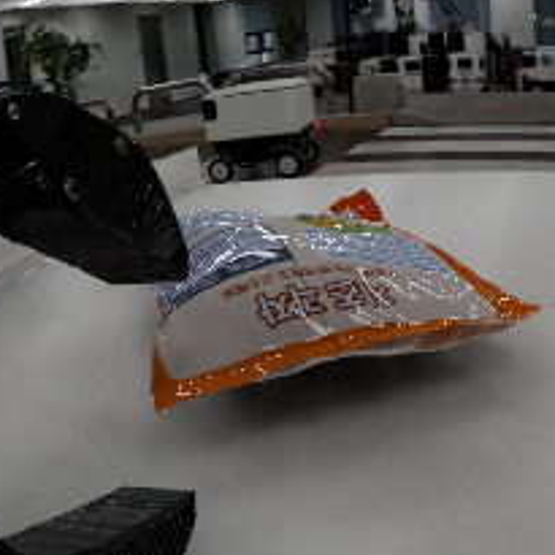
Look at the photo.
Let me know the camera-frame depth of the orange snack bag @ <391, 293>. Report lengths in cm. 24.8 cm.
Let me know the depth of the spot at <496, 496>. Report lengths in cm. 19.2 cm.
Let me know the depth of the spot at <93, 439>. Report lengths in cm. 26.8 cm.
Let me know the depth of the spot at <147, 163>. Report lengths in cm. 17.1 cm.
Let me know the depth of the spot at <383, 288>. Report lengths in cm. 24.9 cm.
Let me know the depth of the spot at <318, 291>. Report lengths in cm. 24.4 cm.
